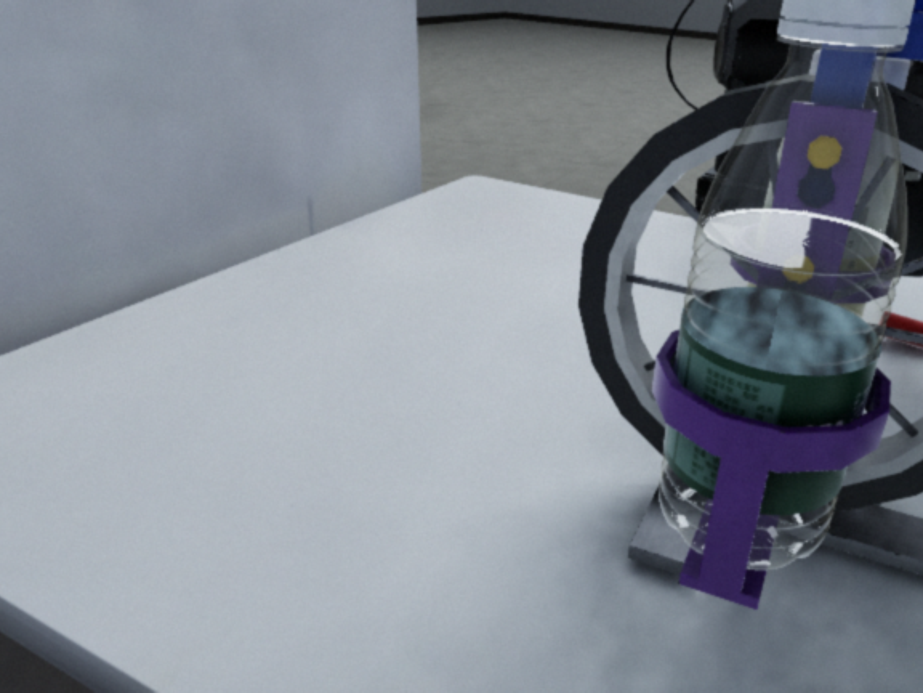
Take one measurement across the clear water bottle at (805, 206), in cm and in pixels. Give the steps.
Real size: about 5.2 cm
Endpoints: (710, 190), (906, 223)
Apparent size = sqrt((906 - 710)^2 + (223 - 190)^2) = 199 px
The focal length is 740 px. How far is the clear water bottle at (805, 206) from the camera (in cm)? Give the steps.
Distance = focal length * real size / apparent size = 740 * 5.2 / 199 = 19.3 cm
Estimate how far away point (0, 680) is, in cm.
49.8
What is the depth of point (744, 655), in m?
0.27
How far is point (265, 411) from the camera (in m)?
0.39
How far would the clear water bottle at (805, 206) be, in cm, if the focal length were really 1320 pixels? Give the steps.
Distance = focal length * real size / apparent size = 1320 * 5.2 / 199 = 34.5 cm
